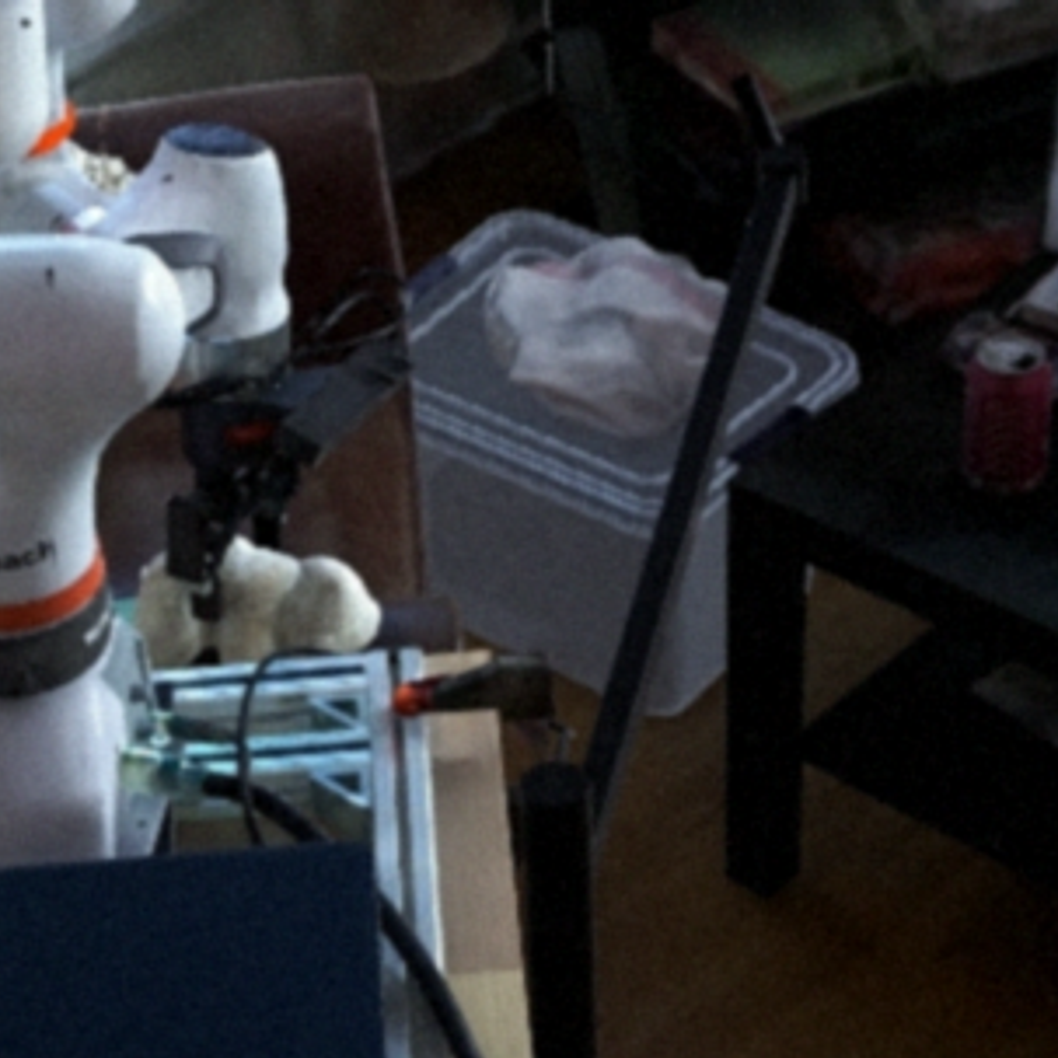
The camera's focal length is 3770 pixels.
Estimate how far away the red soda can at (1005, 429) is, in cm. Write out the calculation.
Real size ≈ 12.9 cm
Edges: (1002, 495), (1011, 335)
Size in pixels = √((1011 - 1002)² + (495 - 335)²) = 160 px
Distance = focal length · real size / size in pixels = 3770 · 12.9 / 160 = 304.0 cm
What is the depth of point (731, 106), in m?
3.795
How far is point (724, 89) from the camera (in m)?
3.795
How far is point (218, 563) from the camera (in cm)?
259.9
